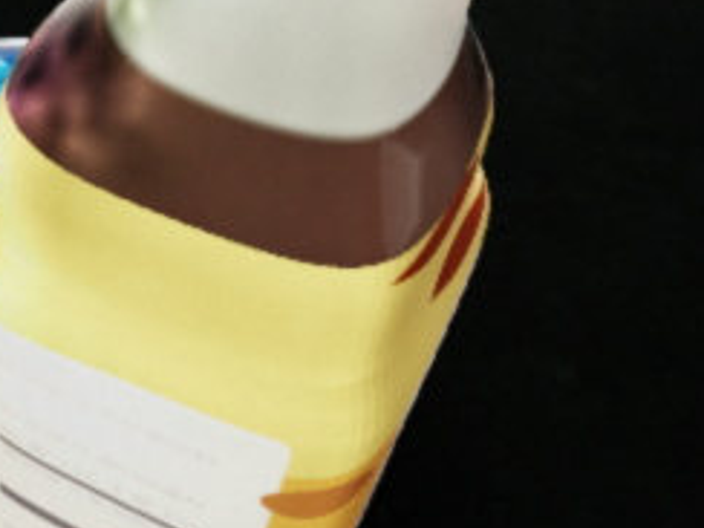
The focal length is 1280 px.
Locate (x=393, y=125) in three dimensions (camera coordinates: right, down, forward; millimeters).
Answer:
(4, -14, 130)

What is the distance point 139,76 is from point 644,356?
226 mm

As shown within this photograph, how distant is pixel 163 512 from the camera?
0.539ft

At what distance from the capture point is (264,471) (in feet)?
0.493

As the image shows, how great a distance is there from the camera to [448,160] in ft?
0.460

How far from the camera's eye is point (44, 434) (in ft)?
0.532

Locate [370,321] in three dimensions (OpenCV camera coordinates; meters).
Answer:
(0.002, 0.006, 0.138)

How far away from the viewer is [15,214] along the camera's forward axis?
0.138 metres

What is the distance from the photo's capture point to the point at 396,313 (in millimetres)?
141

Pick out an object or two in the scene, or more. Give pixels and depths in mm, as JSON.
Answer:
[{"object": "yellow drink bottle", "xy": [217, 217], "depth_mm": 130}]

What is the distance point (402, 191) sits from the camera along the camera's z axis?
133 millimetres

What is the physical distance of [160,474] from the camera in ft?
0.518
